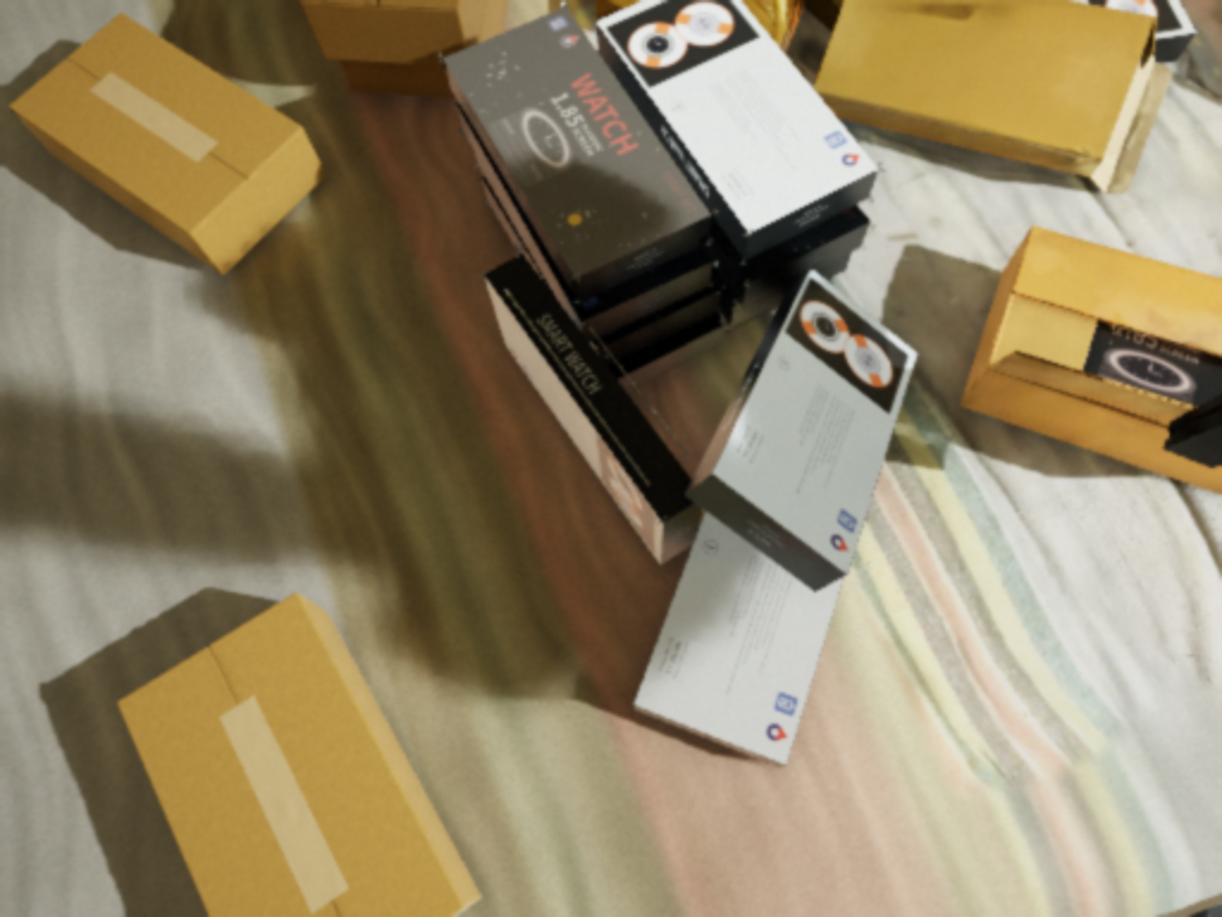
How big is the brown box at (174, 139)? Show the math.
Real size ~ 21.3 cm
Endpoints: (62, 59), (283, 216)
Size in pixels = sqrt((283 - 62)**2 + (216 - 59)**2) = 271 px
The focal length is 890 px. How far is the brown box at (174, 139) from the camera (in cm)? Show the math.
Depth = focal length * real size / size in pixels = 890 * 21.3 / 271 = 70.0 cm
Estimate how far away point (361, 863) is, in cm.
47.8
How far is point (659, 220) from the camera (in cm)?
54.9
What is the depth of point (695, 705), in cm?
52.6
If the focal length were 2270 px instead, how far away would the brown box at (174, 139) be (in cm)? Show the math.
Depth = focal length * real size / size in pixels = 2270 * 21.3 / 271 = 178.4 cm
